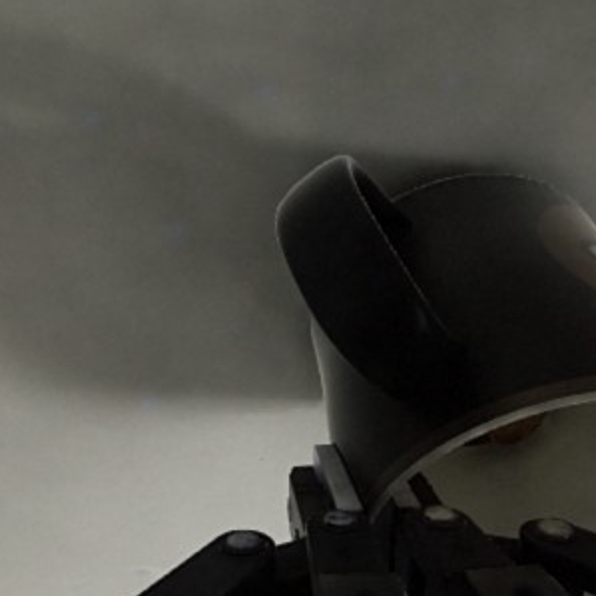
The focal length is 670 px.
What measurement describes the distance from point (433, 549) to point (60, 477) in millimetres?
182

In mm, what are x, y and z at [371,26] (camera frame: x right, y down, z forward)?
(16, -63, 173)

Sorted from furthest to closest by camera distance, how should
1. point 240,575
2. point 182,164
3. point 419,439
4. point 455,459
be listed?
1. point 455,459
2. point 182,164
3. point 419,439
4. point 240,575

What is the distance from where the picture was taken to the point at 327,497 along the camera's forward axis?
0.461 feet

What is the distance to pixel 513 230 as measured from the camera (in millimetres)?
167

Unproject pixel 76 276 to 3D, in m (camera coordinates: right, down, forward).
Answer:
(-0.068, -0.006, 0.199)

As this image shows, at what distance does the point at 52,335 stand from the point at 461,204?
0.13 metres

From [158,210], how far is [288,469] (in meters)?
0.12

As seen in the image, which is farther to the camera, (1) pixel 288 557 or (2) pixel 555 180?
(2) pixel 555 180

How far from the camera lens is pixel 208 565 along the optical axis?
0.10 m

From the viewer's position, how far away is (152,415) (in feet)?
0.77

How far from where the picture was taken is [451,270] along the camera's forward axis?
158 mm

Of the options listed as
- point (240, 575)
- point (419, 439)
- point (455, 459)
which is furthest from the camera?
point (455, 459)

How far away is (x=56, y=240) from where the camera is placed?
19.2 cm

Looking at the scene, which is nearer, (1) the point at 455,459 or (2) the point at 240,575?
(2) the point at 240,575

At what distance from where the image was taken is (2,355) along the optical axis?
0.697 feet

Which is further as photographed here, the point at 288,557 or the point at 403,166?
the point at 403,166

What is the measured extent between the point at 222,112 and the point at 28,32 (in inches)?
1.95

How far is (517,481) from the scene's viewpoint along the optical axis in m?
0.21

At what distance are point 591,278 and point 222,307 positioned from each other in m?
0.11

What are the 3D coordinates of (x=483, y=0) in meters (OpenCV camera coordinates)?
(0.042, -0.067, 0.173)

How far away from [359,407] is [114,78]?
0.331ft

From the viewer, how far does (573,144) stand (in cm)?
19.6
